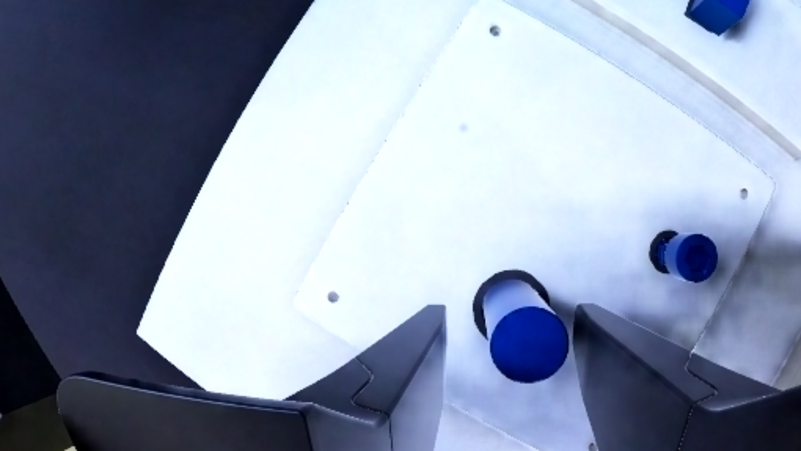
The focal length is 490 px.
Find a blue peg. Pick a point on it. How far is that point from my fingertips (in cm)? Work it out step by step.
Where the fingertips would meet: pixel (510, 327), depth ≈ 10.7 cm
Blue peg: pixel (517, 352), depth ≈ 9.4 cm
Ahead = object depth - fingertip depth = 9.4 - 10.7 = -1.3 cm
Right of the fingertips ≈ 0.0 cm
Down from the fingertips ≈ 0.2 cm
Distance = √(ahead² + right² + down²) = √((-1.3)² + 0.0² + 0.2²) = 1.3 cm
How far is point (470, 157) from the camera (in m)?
0.14
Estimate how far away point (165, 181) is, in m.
0.15
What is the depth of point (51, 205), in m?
0.16
